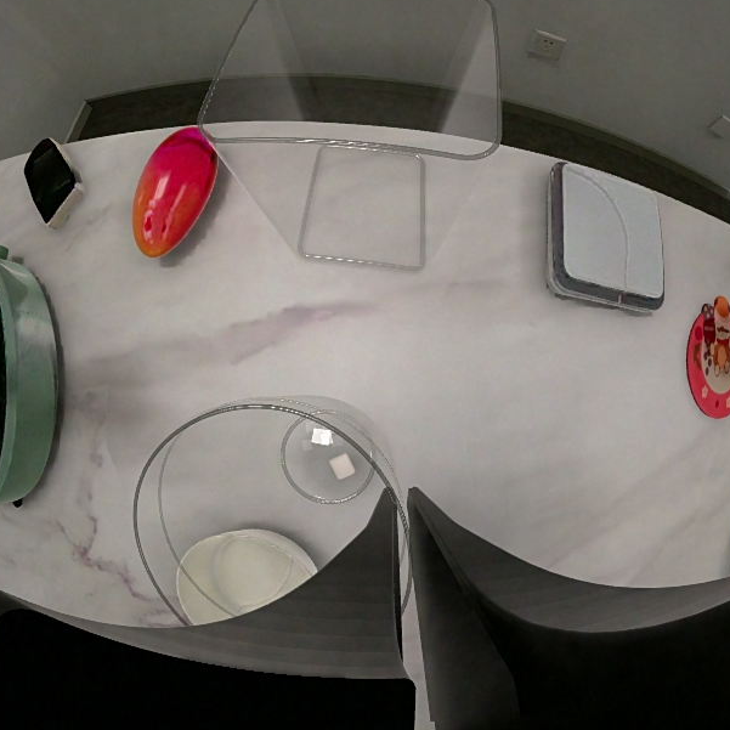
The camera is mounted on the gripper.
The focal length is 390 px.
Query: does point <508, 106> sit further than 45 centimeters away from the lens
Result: Yes
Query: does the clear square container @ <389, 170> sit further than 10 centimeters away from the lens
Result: Yes
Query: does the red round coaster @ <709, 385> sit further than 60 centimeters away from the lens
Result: No
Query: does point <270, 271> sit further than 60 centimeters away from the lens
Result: No
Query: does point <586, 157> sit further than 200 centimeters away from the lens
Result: No
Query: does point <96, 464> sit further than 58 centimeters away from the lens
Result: No
